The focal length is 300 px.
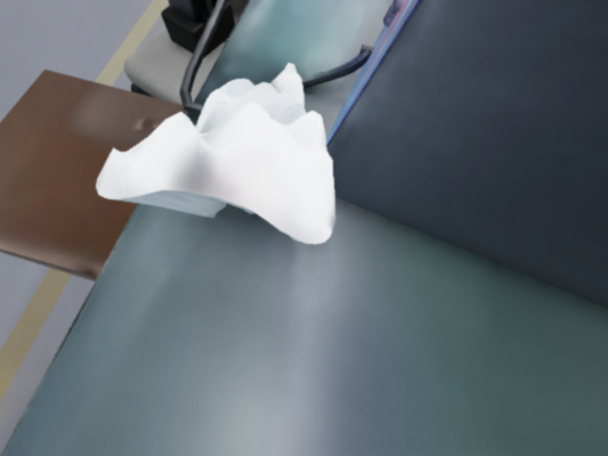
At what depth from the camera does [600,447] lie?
9.0 cm

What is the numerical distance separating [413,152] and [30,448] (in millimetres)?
134

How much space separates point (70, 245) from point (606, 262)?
51.5 centimetres

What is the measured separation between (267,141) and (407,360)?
8.2cm

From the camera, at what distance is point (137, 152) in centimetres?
6.6

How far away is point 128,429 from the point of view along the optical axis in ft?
0.289

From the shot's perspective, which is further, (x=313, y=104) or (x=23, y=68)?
(x=23, y=68)

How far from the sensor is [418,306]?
10.4 centimetres

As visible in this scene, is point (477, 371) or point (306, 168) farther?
point (477, 371)

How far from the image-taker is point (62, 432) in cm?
8.7

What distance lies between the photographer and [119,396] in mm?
91

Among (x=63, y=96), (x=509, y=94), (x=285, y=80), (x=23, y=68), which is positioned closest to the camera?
(x=509, y=94)

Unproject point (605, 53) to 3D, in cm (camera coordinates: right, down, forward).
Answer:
(4.5, -2.6, 4.3)

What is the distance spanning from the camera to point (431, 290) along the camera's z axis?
0.349ft

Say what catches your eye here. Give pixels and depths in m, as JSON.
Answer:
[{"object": "cable", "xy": [188, 102], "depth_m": 0.125}, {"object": "white crumpled cloth", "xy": [262, 131], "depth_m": 0.063}]

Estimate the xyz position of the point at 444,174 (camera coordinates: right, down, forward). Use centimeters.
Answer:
(3.8, -1.4, 8.0)

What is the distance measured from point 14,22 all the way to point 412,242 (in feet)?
5.850

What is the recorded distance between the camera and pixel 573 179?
0.210 ft
